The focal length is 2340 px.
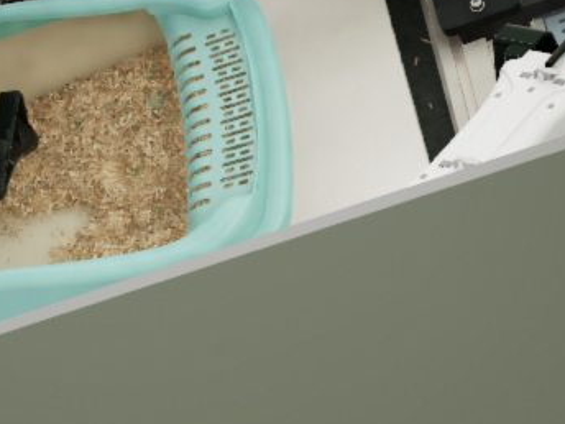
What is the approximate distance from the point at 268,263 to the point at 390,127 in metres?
1.204

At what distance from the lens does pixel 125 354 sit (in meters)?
0.772

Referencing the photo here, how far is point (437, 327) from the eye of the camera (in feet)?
2.577

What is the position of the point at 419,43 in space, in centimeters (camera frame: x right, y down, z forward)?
(11.6, -14.3, 199.4)

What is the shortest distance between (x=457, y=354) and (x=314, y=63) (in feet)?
4.002

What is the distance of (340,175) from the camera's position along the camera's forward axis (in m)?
1.930

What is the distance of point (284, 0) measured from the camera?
6.750ft

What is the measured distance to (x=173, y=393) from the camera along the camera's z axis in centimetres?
79.4

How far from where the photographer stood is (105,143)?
2.002m

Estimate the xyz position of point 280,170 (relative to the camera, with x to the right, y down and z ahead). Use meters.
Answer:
(-0.002, -0.033, 1.832)

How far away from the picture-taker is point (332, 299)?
0.764m

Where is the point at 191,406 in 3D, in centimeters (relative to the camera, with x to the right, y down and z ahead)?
(-3.1, 6.7, 80.2)

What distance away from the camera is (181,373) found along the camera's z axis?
785 mm

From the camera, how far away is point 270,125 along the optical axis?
1.860m

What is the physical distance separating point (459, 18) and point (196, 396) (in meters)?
1.175

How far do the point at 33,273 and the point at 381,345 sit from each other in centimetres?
102.4

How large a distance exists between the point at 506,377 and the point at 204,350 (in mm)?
111

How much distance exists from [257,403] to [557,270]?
0.115 meters
